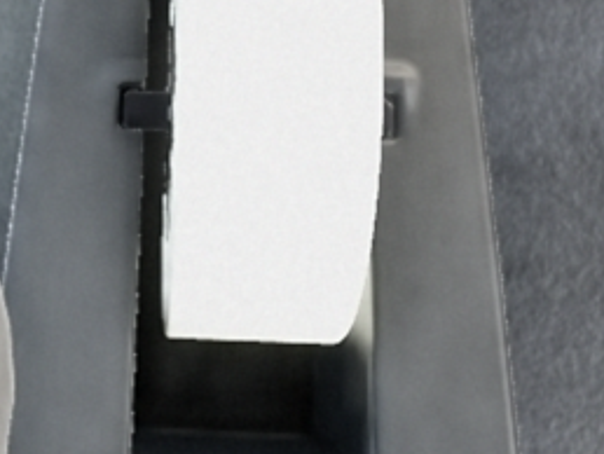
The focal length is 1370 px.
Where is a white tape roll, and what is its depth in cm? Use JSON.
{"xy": [284, 239], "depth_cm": 13.3}
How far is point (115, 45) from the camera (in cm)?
15.6
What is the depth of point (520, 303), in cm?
19.7
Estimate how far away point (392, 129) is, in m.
0.15
